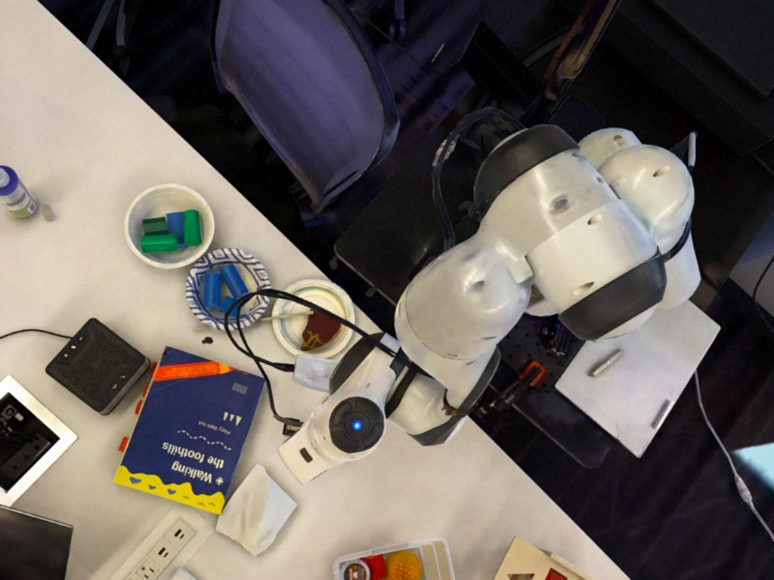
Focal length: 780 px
What's the grasp width for the white tissue?
a. 0.06 m b. 0.10 m
Answer:
b
How wide should I open the fingers to get around the blue book seen at (171,430)?
a. 0.39 m b. 0.79 m c. 0.10 m d. 0.19 m
Answer:
d
